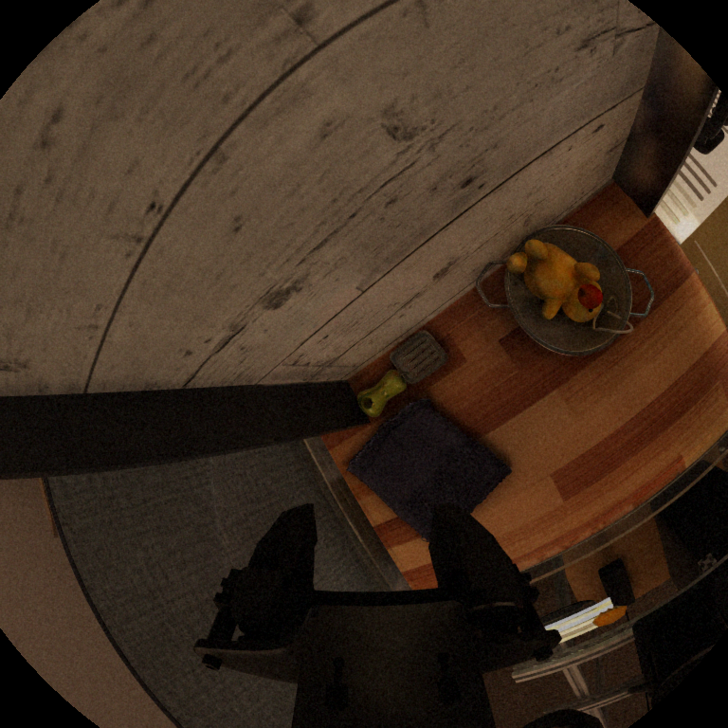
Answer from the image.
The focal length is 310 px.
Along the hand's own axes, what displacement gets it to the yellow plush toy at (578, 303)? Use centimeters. right 14.5, up 9.0, forward 8.6
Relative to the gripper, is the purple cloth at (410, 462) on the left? nope
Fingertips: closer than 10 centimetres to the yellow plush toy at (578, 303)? nope
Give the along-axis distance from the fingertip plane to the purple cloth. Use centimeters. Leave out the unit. 14.2
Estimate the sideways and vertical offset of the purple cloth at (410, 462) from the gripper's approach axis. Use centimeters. right 3.8, down 5.4
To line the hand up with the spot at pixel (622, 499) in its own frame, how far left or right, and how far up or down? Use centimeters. right 21.4, down 6.2
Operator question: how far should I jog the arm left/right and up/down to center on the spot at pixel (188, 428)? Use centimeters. left 8.9, up 2.8
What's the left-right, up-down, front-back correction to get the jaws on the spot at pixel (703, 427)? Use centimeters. right 28.6, up 0.4, forward 3.4
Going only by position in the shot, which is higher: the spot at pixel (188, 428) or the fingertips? the spot at pixel (188, 428)
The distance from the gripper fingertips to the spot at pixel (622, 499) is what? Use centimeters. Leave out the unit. 22.9
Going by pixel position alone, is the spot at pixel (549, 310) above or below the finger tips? above
